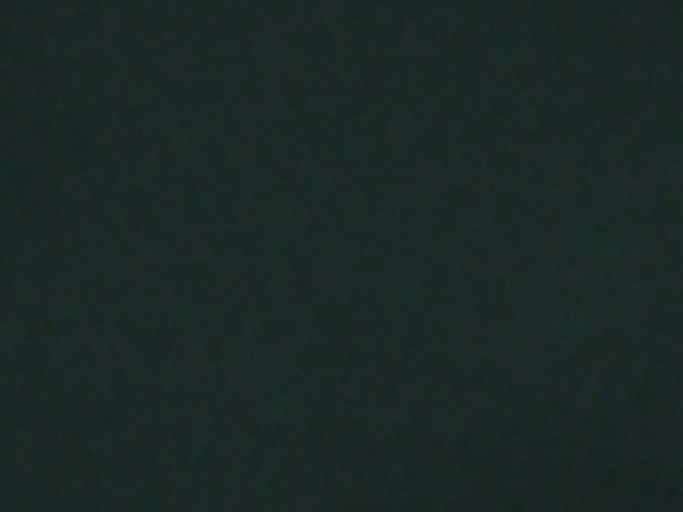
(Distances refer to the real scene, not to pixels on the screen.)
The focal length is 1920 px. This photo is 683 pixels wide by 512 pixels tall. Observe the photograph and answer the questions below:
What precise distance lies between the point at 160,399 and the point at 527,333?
11 millimetres

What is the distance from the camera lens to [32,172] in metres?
0.054

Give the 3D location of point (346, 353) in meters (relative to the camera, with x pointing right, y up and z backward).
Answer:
(0.000, -0.003, -0.057)

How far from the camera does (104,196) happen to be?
55 mm

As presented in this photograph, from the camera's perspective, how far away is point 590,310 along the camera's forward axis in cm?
5.6

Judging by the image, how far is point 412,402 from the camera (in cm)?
5.8

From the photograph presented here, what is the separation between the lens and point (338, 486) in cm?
6.0

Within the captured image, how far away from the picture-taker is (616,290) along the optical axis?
56 mm

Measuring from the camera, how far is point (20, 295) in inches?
2.22

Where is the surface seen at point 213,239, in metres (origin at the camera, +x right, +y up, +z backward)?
(-0.004, 0.000, -0.055)

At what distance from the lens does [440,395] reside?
0.190ft

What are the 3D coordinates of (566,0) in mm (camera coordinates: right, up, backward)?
(6, 7, -51)

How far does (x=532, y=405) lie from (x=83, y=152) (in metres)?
0.016

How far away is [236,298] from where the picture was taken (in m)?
0.056
